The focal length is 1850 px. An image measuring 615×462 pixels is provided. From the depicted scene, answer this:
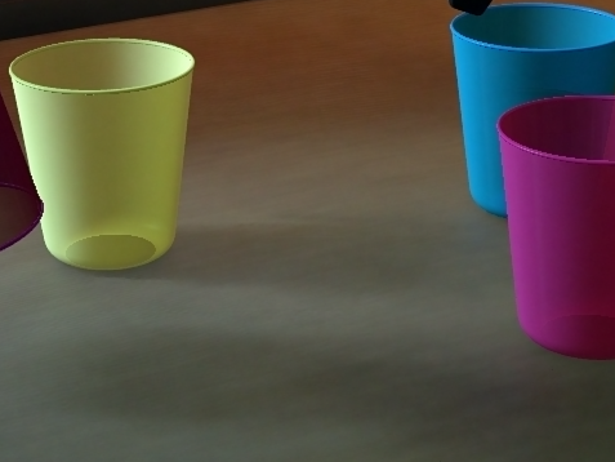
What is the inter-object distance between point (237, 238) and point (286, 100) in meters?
0.200

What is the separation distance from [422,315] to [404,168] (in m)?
0.171

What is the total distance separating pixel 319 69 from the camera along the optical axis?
1.046 meters

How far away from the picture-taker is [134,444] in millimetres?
633

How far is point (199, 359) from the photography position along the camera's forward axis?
695 millimetres

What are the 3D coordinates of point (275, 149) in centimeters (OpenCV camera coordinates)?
(-1.6, -4.1, 91.9)

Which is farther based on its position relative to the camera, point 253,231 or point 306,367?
point 253,231

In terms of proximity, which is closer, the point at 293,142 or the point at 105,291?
the point at 105,291

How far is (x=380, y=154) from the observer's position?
35.84 inches

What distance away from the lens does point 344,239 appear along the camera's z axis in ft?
2.646

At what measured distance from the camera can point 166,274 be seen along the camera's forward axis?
771 mm

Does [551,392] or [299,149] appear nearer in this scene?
[551,392]

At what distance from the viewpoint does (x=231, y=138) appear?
0.934 m

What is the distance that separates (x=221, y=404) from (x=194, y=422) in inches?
0.65

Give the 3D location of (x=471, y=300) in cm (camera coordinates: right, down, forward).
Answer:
(6.5, 2.8, 74.6)

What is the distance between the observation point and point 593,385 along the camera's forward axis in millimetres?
675

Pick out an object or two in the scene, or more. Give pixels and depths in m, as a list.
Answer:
- yellow plastic cup (110,198): 0.752 m
- pink plastic cup (614,281): 0.670 m

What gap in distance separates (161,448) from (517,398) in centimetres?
13.0
